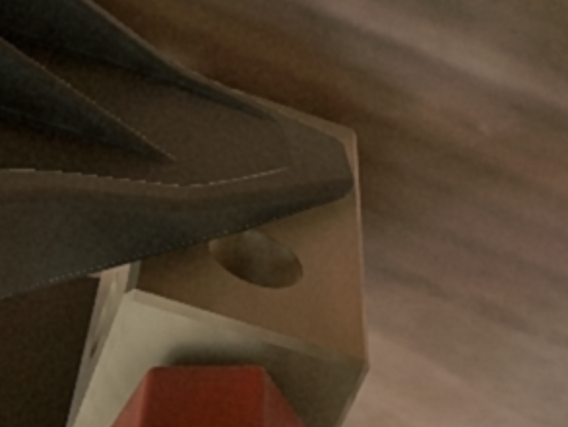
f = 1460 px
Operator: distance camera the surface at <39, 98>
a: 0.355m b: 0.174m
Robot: b
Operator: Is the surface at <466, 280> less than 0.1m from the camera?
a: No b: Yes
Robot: a
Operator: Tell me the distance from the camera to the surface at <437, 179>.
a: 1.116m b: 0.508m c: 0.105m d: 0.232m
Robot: d
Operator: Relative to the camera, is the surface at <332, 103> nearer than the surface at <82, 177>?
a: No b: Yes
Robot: a
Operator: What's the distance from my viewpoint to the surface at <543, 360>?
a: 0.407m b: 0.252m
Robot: b
